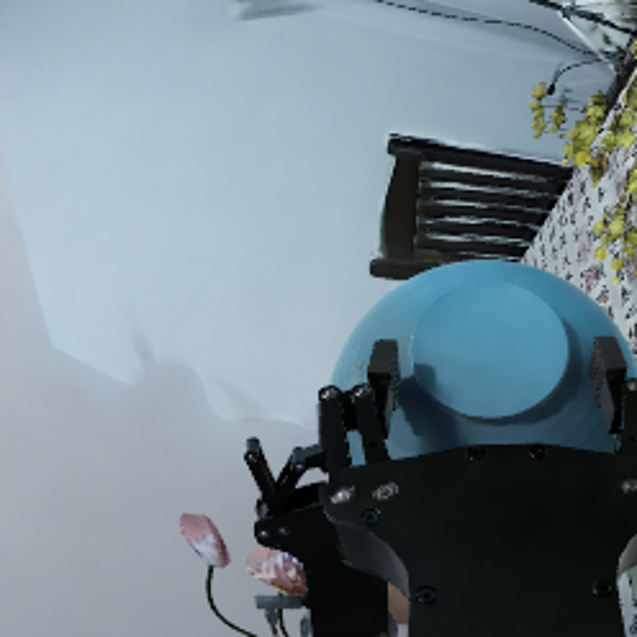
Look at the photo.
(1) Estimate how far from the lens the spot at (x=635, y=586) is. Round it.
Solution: approx. 24 cm
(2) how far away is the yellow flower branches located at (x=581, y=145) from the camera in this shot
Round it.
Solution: approx. 41 cm
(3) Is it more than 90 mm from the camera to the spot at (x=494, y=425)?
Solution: yes
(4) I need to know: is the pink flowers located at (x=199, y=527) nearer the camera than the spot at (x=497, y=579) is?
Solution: no
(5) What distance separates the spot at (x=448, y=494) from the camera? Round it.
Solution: approx. 12 cm
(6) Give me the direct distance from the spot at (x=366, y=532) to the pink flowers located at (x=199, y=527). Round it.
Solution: approx. 52 cm
